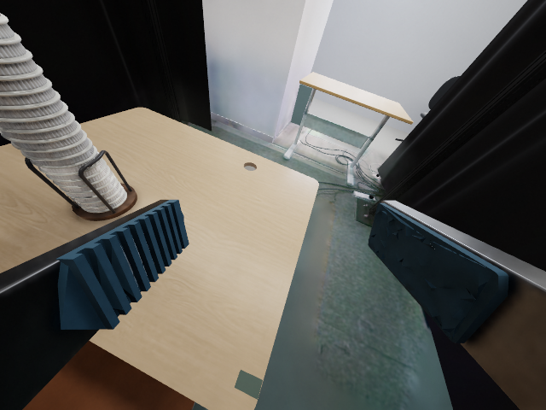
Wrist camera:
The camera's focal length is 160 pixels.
The fingertips would draw level with the spot at x=170, y=359 after a forward move of 7 cm.
For the fingertips to be even with the spot at x=59, y=113, the arm must advance 18 cm.
The lateral move that lines the hand up with the spot at x=170, y=359 is 16 cm to the left.
To center on the spot at x=59, y=113, the arm must translate left.
To aim directly at the spot at x=59, y=113, the end effector must shift, in its own camera frame, up.
The along-axis distance from the fingertips to the spot at x=97, y=202 works out to 22 cm.
